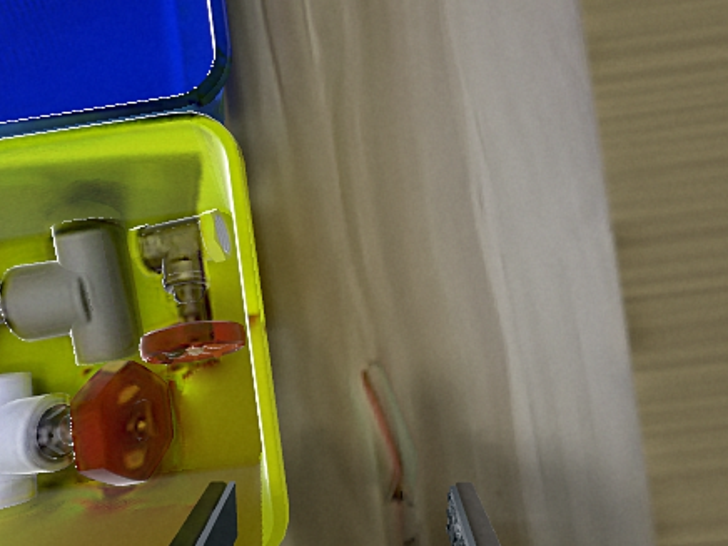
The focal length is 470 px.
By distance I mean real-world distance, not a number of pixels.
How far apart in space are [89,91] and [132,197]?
0.085 m

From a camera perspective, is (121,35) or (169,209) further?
(121,35)

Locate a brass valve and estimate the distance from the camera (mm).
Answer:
(187,283), 235 mm

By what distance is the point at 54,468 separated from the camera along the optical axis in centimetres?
23.0

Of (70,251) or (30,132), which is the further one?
(70,251)

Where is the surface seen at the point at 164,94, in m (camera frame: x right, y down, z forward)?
(-0.112, -0.100, 0.274)

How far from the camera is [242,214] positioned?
186 mm

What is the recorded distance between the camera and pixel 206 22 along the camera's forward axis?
275 mm

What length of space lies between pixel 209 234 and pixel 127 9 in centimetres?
15.1

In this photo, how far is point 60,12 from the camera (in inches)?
11.06

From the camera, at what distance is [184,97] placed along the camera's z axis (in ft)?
0.627

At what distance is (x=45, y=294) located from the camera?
0.739ft

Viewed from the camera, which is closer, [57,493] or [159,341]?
[159,341]

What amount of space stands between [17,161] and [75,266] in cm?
5.2

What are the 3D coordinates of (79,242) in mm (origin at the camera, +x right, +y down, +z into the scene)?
(-137, -14, 230)

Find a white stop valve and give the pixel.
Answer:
[0,460]

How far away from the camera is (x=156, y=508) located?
0.220 meters

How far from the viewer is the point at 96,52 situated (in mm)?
278

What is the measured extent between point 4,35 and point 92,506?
26.7cm
